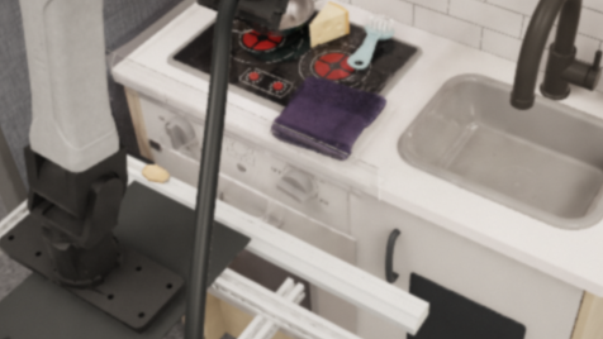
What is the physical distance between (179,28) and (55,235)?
439mm

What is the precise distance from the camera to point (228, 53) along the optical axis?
556 millimetres

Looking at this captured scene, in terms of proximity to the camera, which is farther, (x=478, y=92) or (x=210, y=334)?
(x=210, y=334)

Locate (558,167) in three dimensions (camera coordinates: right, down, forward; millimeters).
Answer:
(313, -2, 1058)

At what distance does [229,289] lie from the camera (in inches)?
34.54

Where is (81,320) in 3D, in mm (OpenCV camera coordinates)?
(-211, 146, 857)

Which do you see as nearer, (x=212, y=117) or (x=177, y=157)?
(x=212, y=117)

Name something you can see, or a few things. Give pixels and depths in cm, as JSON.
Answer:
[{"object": "light blue brush", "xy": [384, 30], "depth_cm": 112.4}, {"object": "yellow cheese", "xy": [331, 13], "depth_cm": 112.7}, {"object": "tap", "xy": [592, 81], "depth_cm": 100.3}, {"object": "oven knob", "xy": [181, 135], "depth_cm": 112.5}]

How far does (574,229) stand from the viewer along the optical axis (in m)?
0.91

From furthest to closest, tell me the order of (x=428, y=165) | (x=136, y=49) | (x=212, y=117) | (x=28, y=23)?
(x=136, y=49)
(x=428, y=165)
(x=28, y=23)
(x=212, y=117)

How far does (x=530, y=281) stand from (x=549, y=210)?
0.12 meters

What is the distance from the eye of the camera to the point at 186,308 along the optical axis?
516 mm

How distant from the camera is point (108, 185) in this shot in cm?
80.3

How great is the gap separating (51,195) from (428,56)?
0.53 m

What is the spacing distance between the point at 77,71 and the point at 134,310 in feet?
0.80

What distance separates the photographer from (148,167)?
99.5 centimetres

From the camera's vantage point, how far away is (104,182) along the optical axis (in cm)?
79.8

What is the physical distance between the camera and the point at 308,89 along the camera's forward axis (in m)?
1.05
